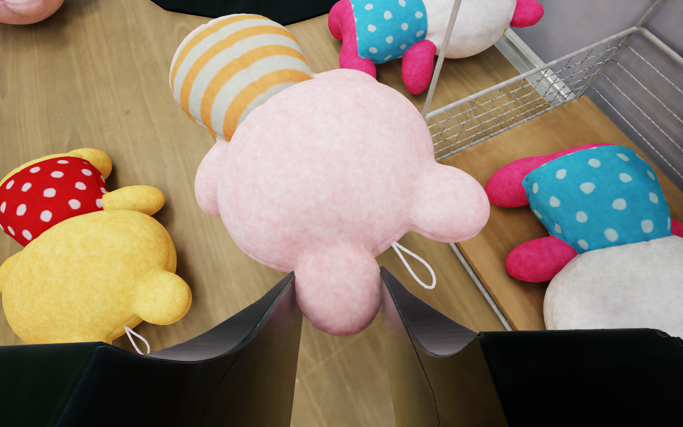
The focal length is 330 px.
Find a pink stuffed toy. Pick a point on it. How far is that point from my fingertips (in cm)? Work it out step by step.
Where the fingertips would meet: at (338, 266), depth ~ 14.2 cm
Pink stuffed toy: at (274, 158), depth ~ 12.9 cm
Forward = object depth - fingertip depth = 12.9 - 14.2 = -1.3 cm
Right of the fingertips ~ -2.5 cm
Down from the fingertips ~ -4.4 cm
Total distance = sqrt(forward**2 + right**2 + down**2) = sqrt((-1.3)**2 + (-2.5)**2 + (-4.4)**2) = 5.2 cm
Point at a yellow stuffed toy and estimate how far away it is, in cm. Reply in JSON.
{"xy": [110, 262], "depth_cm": 21.7}
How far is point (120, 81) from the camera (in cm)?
37.9
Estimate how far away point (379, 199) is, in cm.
13.2
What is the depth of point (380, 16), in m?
0.30
